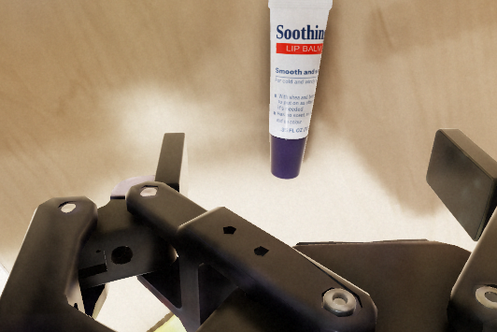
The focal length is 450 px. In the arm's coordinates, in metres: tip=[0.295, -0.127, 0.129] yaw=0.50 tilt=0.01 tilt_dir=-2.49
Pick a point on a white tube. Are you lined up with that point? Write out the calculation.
White tube: pixel (303, 14)
Going straight down, the gripper lands at: (289, 106)
Offset right in the image ≈ 0.004 m
Offset up in the image ≈ 0.037 m
Image right, in the arm's axes = (cos(yaw), sin(yaw)) = (cos(0.50), sin(0.50)) = (0.878, 0.479)
Image up, in the arm's axes = (-sin(yaw), cos(yaw)) = (-0.479, 0.878)
Move = offset right · image right + offset up · image up = 0.004 · (0.878, 0.479) + 0.037 · (-0.479, 0.878) = (-0.014, 0.034) m
Target = tip + move = (0.295, -0.127) + (-0.014, 0.034) = (0.281, -0.093) m
Distance to move = √((-0.014)² + 0.034²) = 0.037 m
Lined up (within 0.02 m)? 0.037 ≥ 0.02, so no
